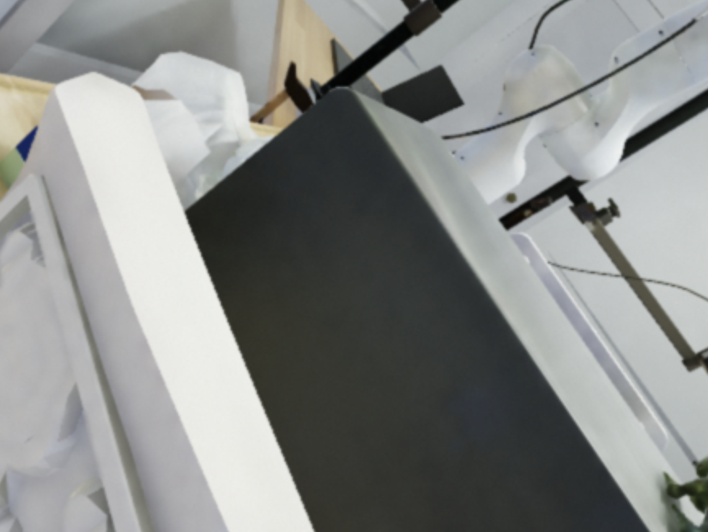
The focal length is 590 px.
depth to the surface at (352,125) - 11.4 inches
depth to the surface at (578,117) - 36.6 inches
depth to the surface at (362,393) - 12.0 inches
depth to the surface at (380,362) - 11.8 inches
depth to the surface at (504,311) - 11.0 inches
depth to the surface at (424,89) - 70.3 inches
